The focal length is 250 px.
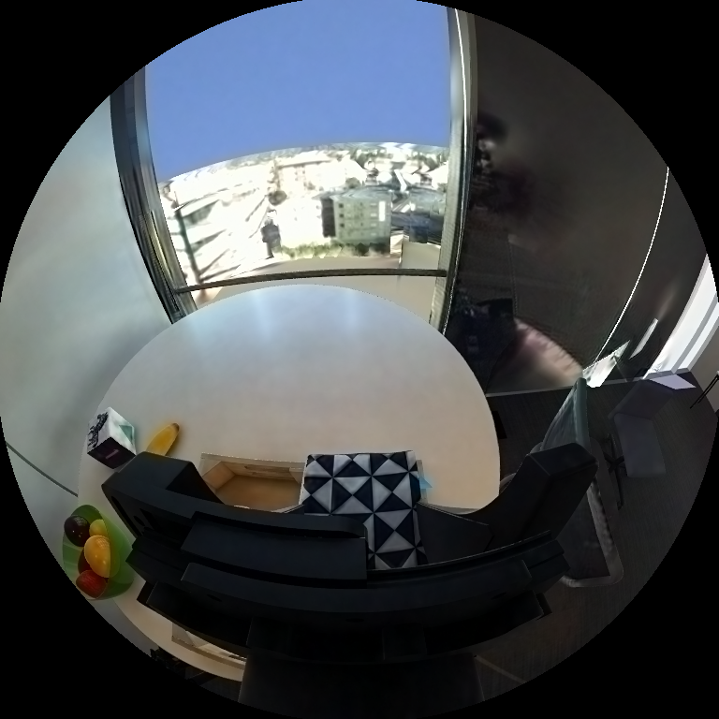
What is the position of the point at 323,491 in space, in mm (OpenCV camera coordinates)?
(-23, 83, 141)

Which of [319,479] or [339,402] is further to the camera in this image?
[339,402]

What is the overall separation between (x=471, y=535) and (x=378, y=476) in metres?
0.089

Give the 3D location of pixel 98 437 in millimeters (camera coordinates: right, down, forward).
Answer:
(-458, 137, 252)

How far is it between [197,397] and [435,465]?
0.455 metres

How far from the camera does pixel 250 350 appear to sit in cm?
52.3

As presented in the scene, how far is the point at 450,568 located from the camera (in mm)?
29

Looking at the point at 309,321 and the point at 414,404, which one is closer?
the point at 414,404

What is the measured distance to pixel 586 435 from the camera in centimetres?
32.4

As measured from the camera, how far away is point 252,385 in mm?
451

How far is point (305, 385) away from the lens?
1.475ft

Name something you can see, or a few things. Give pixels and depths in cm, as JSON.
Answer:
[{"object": "banana", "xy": [161, 445], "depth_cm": 31.7}, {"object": "chair", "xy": [627, 416], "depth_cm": 92.2}, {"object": "soft block", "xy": [109, 447], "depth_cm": 26.2}]

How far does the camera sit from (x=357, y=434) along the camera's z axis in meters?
0.376

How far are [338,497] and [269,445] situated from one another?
0.263 metres

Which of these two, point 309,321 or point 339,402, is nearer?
point 339,402

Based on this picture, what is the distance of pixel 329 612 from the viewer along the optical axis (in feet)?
0.061

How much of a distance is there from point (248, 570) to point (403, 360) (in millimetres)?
476

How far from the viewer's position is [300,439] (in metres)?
0.370
